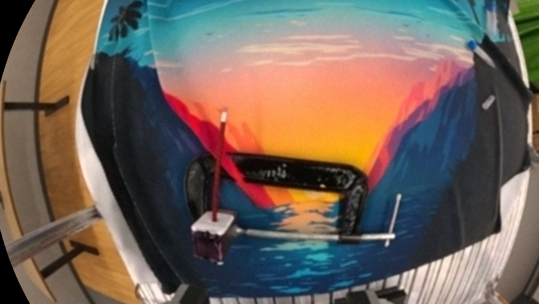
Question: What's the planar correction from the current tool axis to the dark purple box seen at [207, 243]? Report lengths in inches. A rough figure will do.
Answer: 4 left, 2 down

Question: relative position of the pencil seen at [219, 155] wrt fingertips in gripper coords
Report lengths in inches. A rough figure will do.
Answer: 3 left, 2 up, 7 forward

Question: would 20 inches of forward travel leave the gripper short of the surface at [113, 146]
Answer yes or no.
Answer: No.

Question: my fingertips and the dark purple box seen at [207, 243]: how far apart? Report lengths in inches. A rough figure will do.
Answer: 7

